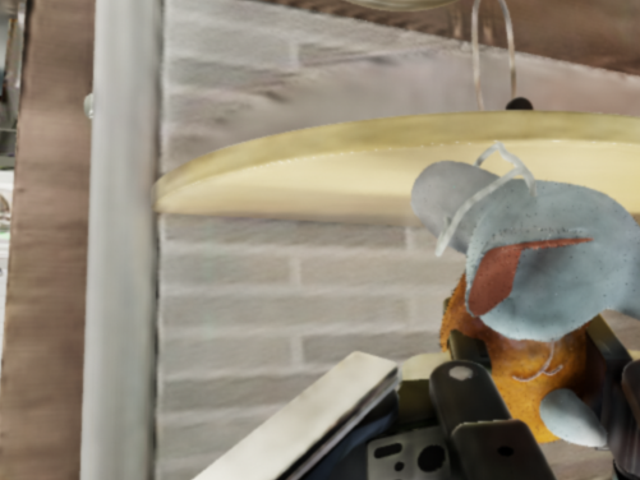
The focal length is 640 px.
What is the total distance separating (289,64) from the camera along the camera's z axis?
0.292 meters

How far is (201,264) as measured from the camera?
0.266 m

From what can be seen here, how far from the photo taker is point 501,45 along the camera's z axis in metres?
0.365

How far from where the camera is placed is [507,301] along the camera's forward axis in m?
0.119

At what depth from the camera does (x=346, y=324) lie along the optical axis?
282mm

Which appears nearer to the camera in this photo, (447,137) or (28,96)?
(447,137)

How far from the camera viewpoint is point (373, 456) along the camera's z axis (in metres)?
0.113

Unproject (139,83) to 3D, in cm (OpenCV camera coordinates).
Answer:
(-7.0, -6.1, 26.1)

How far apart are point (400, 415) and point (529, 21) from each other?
0.325 meters

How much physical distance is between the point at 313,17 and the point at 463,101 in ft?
0.277

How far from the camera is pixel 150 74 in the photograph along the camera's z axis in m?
0.265

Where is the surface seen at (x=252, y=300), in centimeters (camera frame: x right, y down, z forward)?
(-2.7, 2.5, 27.0)

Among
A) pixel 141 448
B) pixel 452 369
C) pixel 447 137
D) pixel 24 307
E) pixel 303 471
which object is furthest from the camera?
pixel 24 307

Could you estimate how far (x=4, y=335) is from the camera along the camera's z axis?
0.857 ft

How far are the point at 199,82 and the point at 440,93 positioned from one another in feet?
0.383

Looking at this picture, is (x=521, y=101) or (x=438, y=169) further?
(x=521, y=101)

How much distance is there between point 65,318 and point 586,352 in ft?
0.680
